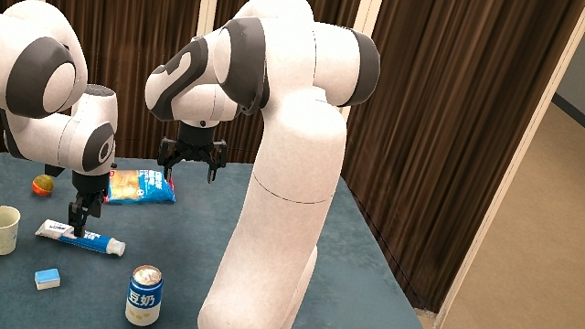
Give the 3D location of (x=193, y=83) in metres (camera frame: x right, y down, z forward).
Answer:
(-0.160, -0.130, 0.991)

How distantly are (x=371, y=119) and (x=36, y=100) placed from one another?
131.6 centimetres

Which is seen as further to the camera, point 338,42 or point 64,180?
point 64,180

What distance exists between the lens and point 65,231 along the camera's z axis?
1364mm

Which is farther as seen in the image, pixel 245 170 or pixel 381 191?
pixel 381 191

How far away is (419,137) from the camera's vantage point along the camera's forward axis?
1952 millimetres

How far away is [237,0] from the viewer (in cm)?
185.5

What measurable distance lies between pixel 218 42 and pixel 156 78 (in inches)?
14.27

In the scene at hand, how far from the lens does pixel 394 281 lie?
1517 mm

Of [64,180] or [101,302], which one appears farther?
[64,180]

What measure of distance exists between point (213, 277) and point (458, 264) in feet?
3.741

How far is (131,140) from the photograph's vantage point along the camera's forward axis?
213.7 centimetres

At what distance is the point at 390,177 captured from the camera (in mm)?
2038

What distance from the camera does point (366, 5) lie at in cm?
172.4

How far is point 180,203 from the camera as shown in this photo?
159.3 centimetres

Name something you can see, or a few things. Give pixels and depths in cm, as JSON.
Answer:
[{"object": "small block", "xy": [51, 281], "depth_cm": 125.1}]

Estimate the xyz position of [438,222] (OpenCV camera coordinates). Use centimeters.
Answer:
(50.4, 20.1, 212.5)

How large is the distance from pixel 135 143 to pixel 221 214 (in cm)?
69.8
